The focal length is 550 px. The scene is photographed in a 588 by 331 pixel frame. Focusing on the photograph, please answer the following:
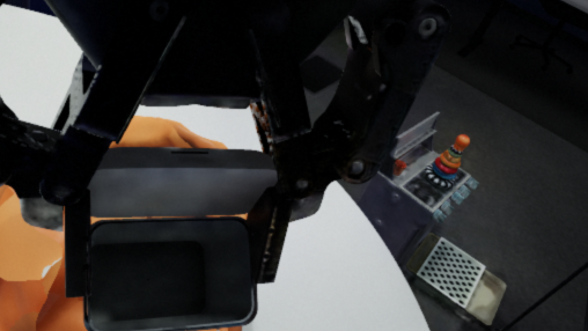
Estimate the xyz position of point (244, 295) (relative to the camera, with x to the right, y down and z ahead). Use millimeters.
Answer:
(-18, 48, 204)

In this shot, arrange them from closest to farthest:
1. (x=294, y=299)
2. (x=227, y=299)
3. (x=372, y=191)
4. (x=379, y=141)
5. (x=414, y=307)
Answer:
(x=379, y=141), (x=227, y=299), (x=294, y=299), (x=414, y=307), (x=372, y=191)

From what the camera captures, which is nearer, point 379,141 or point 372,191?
point 379,141

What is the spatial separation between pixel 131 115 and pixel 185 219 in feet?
0.217

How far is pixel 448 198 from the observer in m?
2.083

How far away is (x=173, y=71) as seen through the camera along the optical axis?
0.141 m

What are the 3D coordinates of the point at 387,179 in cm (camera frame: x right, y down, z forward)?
(33.7, 5.3, 201.1)

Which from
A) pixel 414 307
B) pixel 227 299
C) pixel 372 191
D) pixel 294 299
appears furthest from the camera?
pixel 372 191

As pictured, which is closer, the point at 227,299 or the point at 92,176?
the point at 92,176

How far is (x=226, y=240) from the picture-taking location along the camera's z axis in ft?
0.751

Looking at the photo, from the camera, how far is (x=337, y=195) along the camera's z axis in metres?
0.609

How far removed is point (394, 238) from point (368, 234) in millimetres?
1543

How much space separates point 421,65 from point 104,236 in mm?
142

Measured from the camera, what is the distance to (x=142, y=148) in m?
0.160

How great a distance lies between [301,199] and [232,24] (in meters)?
0.066

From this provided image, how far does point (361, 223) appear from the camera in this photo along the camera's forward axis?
0.583 metres

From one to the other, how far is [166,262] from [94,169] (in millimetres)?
124

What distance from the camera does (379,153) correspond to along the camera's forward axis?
17.5 cm

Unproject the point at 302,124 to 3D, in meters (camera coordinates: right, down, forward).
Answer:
(0.002, -0.011, 0.154)

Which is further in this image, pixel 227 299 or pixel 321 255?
pixel 321 255

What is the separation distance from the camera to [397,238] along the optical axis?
2.064 meters

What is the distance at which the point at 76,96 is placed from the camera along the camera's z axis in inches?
5.61

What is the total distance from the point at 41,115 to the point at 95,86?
0.467 metres
